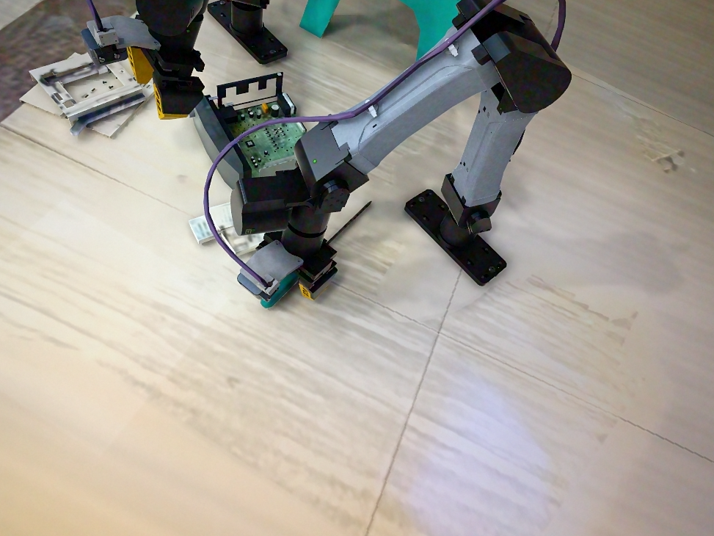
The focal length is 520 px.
What's the 3D distance the spot at [218, 257] to the spot at [651, 157]?
1: 95.4 cm
2: 188.2 cm
Answer: 1
What's the 3D distance the spot at [445, 460] to the spot at [561, 357]?
1: 6.5 cm
2: 26.8 cm
3: 13.2 cm
Answer: 2
What's the 3D distance the spot at [62, 348] to the spot at [12, 527]?
1: 10.8 cm
2: 21.5 cm
Answer: 2
Which one is farther, camera-wise: the spot at [12, 527] or the spot at [651, 157]?
1: the spot at [651, 157]
2: the spot at [12, 527]
Answer: 1
the camera and the spot at [445, 460] less than 40 cm apart?
1: Yes
2: No
Answer: 2
Order the spot at [62, 348] and the spot at [218, 257] by distance to the camera: which is closest?
1: the spot at [218, 257]
2: the spot at [62, 348]
Answer: 2
